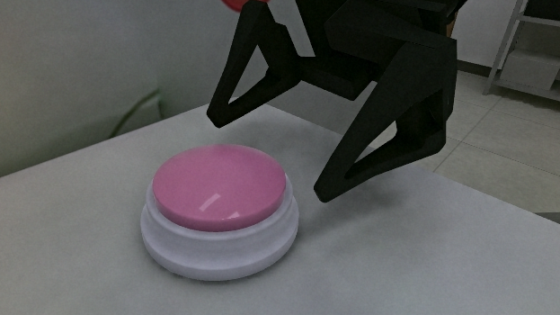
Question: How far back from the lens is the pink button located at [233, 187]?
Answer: 17.5 cm

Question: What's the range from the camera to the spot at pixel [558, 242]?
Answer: 21.1 cm

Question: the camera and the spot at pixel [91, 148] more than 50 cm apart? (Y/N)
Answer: N

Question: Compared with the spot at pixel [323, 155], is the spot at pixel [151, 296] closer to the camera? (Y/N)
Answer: Y

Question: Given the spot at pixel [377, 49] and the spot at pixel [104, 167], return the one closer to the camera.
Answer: the spot at pixel [377, 49]

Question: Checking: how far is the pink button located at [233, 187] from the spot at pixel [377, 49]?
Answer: 10.0 cm

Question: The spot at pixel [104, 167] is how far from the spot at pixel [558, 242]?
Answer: 29.1 cm

